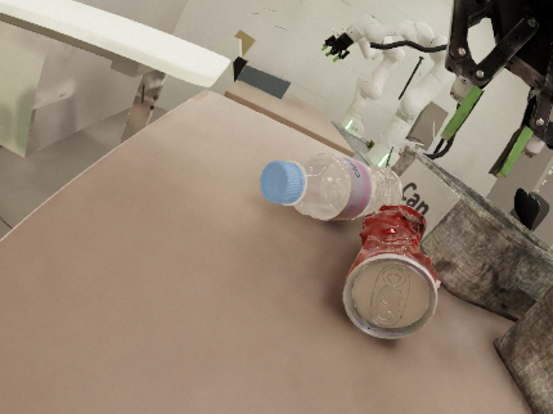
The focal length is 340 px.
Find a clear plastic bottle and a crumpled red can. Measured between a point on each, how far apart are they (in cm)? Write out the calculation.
Clear plastic bottle: at (324, 180), depth ≈ 24.9 cm
Crumpled red can: at (390, 293), depth ≈ 16.2 cm
Difference across the image ≈ 6.5 cm
Depth difference = 24.9 - 16.2 = 8.7 cm
Distance = √(difference across the image² + depth difference²) = √(6.5² + 8.7²) = 10.9 cm
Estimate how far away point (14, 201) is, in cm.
118.5
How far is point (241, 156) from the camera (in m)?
0.329
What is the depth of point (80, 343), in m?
0.090
